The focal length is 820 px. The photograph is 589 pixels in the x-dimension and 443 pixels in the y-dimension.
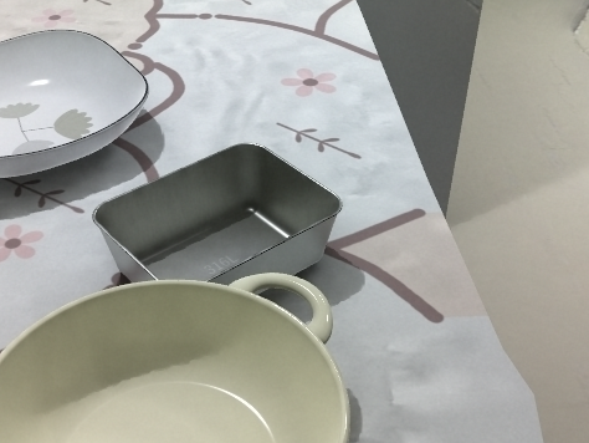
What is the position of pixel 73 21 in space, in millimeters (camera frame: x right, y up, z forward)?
(-219, 198, 822)

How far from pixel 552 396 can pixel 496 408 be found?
3.459 ft

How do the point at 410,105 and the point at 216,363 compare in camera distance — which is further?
the point at 410,105

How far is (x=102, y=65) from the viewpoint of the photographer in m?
0.697

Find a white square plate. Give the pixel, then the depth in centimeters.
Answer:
(83, 82), 70.0 centimeters

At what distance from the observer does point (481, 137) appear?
81.96 inches

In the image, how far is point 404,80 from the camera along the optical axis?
1.551 m

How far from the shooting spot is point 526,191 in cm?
190.3

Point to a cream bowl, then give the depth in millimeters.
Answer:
[249, 428], 421 millimeters

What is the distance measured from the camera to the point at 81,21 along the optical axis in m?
0.822

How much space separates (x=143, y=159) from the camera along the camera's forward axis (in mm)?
629

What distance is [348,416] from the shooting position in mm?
370

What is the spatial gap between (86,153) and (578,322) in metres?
1.206

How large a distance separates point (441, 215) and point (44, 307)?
0.898ft

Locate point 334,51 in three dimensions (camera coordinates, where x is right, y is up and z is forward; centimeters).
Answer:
(3.7, 15.6, 77.5)

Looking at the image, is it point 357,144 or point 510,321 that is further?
point 510,321

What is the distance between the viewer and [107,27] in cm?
81.1

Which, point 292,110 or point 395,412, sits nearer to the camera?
point 395,412

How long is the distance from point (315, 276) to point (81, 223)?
6.65 inches
